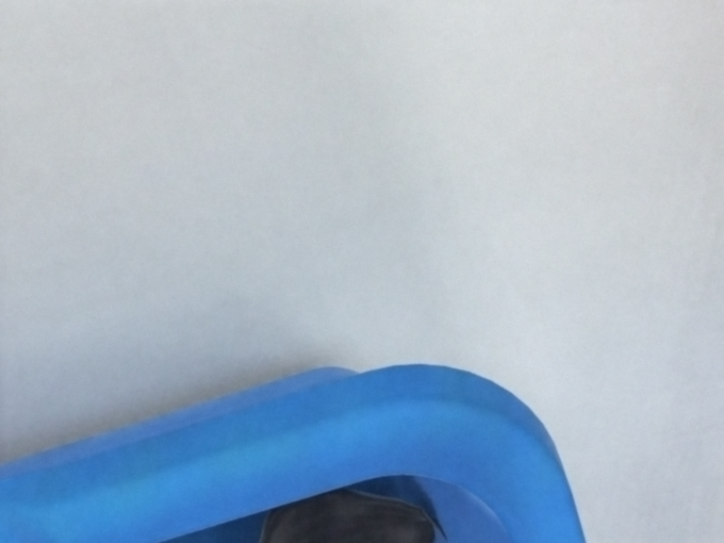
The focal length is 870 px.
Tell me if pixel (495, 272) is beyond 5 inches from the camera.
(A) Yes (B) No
(A) Yes
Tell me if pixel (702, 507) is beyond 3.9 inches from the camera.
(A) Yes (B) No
(A) Yes
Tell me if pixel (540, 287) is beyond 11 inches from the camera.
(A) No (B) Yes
(A) No
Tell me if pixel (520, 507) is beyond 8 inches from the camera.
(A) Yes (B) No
(B) No
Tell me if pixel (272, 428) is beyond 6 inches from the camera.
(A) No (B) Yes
(A) No
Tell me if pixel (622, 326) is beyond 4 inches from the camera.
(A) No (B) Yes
(B) Yes
